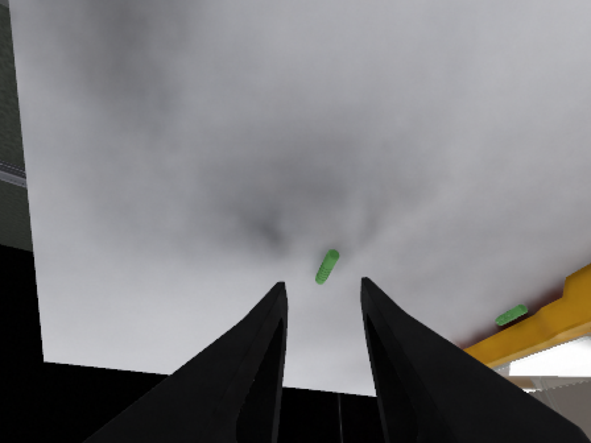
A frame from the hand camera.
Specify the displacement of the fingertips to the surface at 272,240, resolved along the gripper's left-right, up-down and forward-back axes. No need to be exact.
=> Left by 2 centimetres, up by 2 centimetres, forward by 1 centimetre
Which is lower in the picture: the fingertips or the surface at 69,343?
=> The surface at 69,343
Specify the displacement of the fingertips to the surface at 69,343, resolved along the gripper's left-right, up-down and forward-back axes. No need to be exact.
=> Left by 21 centimetres, down by 11 centimetres, forward by 5 centimetres
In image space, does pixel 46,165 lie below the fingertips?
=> No
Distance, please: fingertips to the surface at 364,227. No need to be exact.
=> 3 centimetres
